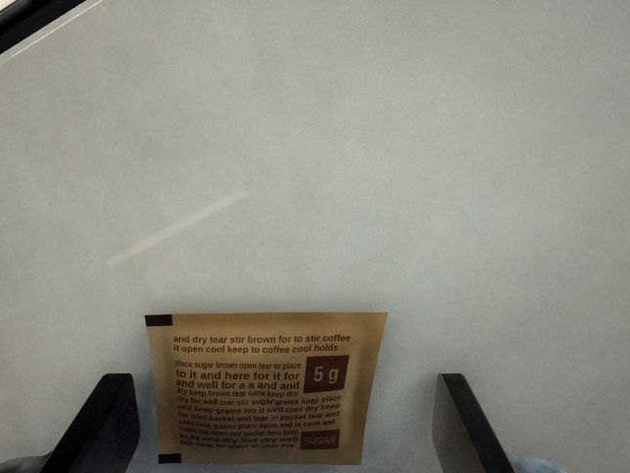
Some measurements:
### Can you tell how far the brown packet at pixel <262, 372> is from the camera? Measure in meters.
0.134 m.

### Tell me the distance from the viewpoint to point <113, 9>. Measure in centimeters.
11.1 cm.

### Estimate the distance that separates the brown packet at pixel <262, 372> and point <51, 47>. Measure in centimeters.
9.8 cm.

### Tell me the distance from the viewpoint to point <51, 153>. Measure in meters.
0.121 m.

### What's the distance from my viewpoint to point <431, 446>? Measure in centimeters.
15.2 cm.

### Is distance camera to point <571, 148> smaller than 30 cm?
Yep.

